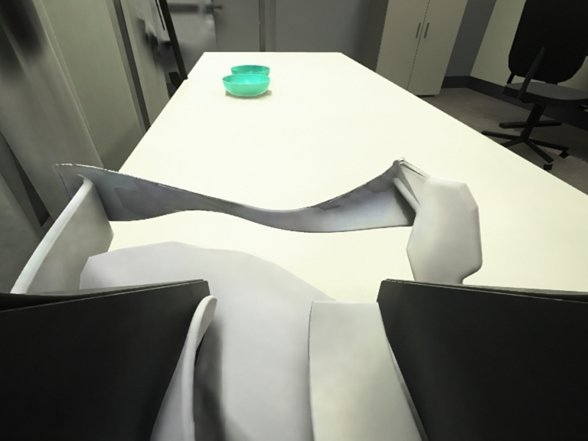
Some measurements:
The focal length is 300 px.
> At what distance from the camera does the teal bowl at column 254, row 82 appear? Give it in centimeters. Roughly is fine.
100 cm
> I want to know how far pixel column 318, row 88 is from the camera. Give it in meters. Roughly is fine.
1.03 m
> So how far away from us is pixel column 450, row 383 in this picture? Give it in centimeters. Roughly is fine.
6 cm
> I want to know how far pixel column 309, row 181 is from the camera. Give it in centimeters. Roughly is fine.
51 cm
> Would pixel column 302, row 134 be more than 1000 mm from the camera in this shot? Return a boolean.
False
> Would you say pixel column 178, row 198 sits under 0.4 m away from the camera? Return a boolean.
True
